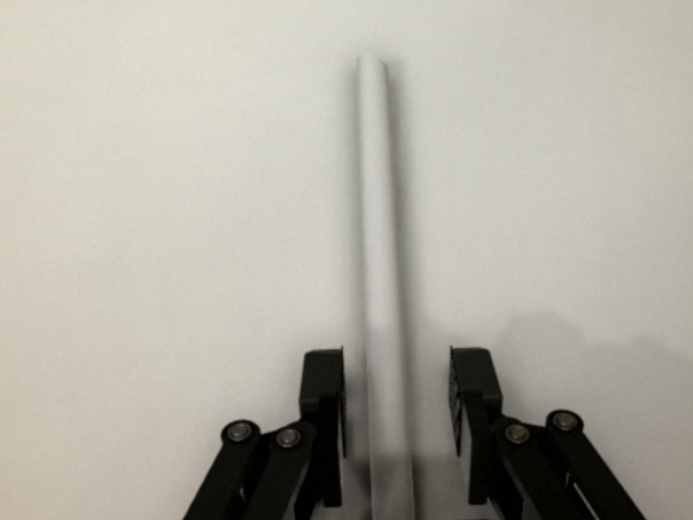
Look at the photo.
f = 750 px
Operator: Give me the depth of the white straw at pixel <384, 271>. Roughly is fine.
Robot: 19 centimetres
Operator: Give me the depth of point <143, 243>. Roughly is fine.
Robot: 20 centimetres
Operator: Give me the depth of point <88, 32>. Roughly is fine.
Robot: 24 centimetres
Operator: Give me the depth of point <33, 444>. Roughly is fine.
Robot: 18 centimetres
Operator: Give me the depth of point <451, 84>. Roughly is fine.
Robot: 23 centimetres
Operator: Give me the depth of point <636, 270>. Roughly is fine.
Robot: 20 centimetres
